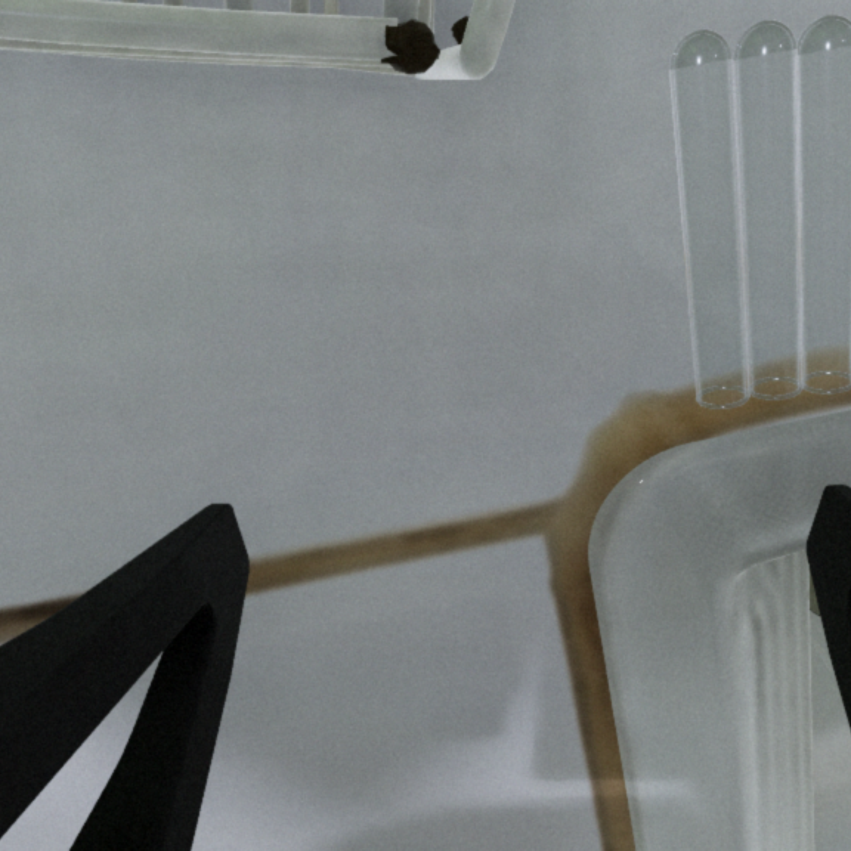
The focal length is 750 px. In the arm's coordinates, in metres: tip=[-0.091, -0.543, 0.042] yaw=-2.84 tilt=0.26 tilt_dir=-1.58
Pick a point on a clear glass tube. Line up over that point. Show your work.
Clear glass tube: pixel (717, 324)
Spot straight below the gripper: (500, 400)
Gap right in the image ≈ 0.044 m
Gap up in the image ≈ 0.019 m
Image right, in the arm's axes = (cos(yaw), sin(yaw)) = (cos(-2.84), sin(-2.84)) = (-0.955, -0.297)
Image up, in the arm's axes = (-sin(yaw), cos(yaw)) = (0.297, -0.955)
Move = gap right × image right + gap up × image up = 0.044 × (-0.955, -0.297) + 0.019 × (0.297, -0.955) = (-0.036, -0.031) m
Goal = tip + move = (-0.091, -0.543) + (-0.036, -0.031) = (-0.127, -0.574) m
Length of the move = √((-0.036)² + (-0.031)²) = 0.048 m
Lined up already (within 0.02 m)? 0.048 ≥ 0.02, so no
